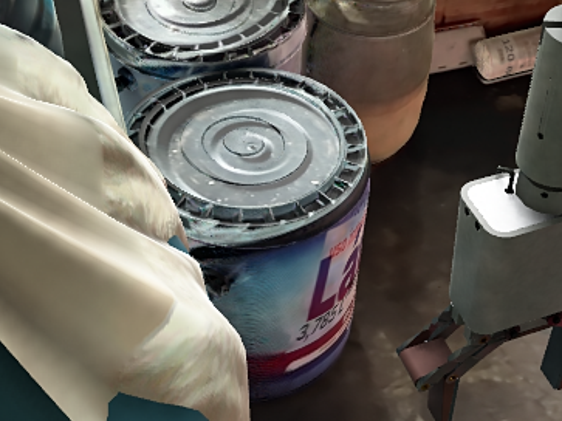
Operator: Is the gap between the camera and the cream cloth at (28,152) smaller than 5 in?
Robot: No.
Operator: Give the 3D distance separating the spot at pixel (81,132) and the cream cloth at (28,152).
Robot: 0.8 in.
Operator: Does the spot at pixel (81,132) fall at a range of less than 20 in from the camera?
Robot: Yes.
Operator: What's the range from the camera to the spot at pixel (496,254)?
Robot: 16.5 in.
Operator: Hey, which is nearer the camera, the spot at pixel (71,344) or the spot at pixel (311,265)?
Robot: The spot at pixel (71,344).
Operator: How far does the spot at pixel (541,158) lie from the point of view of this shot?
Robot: 15.6 in.
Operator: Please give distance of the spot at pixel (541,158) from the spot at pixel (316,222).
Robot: 7.1 in.
